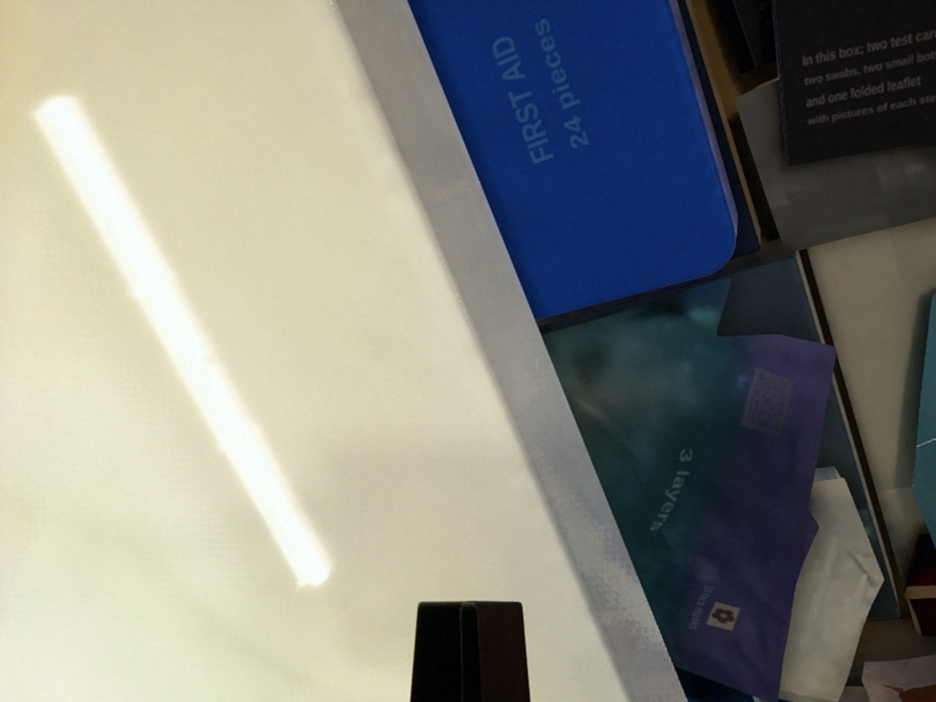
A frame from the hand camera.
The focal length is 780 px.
Query: I want to point straight at the spot at (25, 171). In my camera view, up or down?
Result: up
Query: Ignoring left-right and up-down, how far ahead of the fingers along the gripper's axis is the spot at (166, 365)? (in cm) Number only.
Result: 11.9
Query: Ignoring left-right and up-down, how far ahead of the fingers along the gripper's axis is the spot at (25, 171)? (in cm) Number only.
Result: 13.0
Query: Moving forward 6 centimeters along where it's aimed, does the hand stay short of the spot at (389, 271)? (Y/N)
Result: Y.
Query: Sideways move to line up with the spot at (25, 171), please. (in cm) Number only. Count right as positive.
Result: -11.4
Query: how much up/down does the arm need to go, in the end effector's frame, to face the spot at (389, 271) straight on
(in cm) Number only. Use signs: + is down.
Result: -1.5
